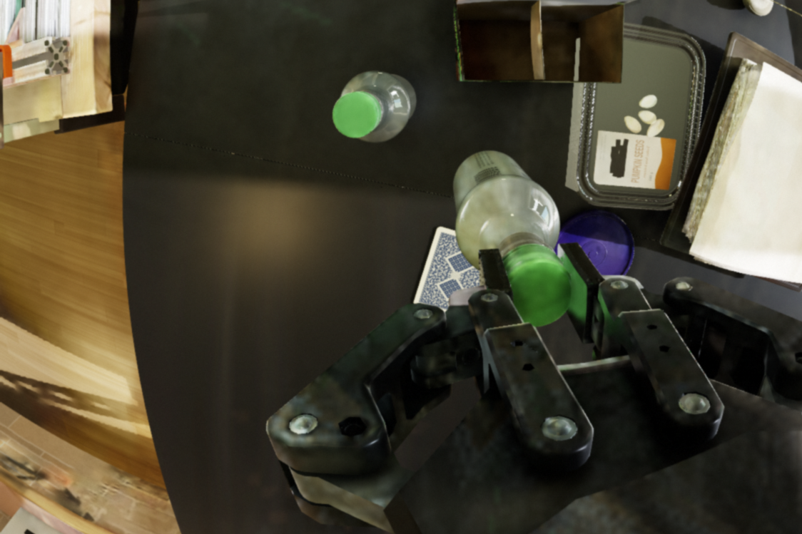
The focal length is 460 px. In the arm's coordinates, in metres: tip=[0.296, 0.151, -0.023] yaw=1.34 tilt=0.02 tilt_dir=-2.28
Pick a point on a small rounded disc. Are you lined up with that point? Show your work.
Small rounded disc: pixel (752, 1)
Spot straight below the gripper: (522, 256)
Error right in the image ≈ 0.276 m
Error up in the image ≈ 0.152 m
Image right, in the arm's axes = (cos(yaw), sin(yaw)) = (cos(1.34), sin(1.34)) = (0.229, 0.973)
Image up, in the arm's axes = (-sin(yaw), cos(yaw)) = (-0.973, 0.229)
Move = error right × image right + error up × image up = 0.276 × (0.229, 0.973) + 0.152 × (-0.973, 0.229) = (-0.085, 0.303) m
Goal = tip + move = (0.296, 0.151) + (-0.085, 0.303) = (0.211, 0.454) m
Distance to move = √((-0.085)² + 0.303²) = 0.315 m
Lined up (within 0.02 m)? 0.315 ≥ 0.02, so no
